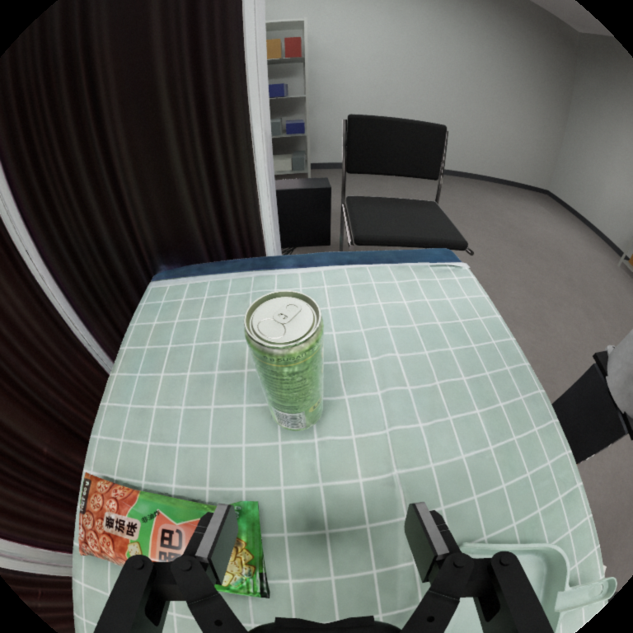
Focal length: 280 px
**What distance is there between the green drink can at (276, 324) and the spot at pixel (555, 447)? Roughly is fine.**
They're about 0.36 meters apart.

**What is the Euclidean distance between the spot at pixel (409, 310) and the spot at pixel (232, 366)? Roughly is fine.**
About 0.26 meters.

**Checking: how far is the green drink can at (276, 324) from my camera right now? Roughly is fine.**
That's 0.19 meters.

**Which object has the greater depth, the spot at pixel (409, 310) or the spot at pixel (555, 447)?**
Farther: the spot at pixel (409, 310)

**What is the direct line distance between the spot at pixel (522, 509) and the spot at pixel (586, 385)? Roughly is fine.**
Estimated: 0.30 meters.

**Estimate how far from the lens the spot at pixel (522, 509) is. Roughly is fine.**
The spot at pixel (522, 509) sits about 0.19 meters away.

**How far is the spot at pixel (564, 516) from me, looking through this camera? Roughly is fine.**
0.17 meters or so.

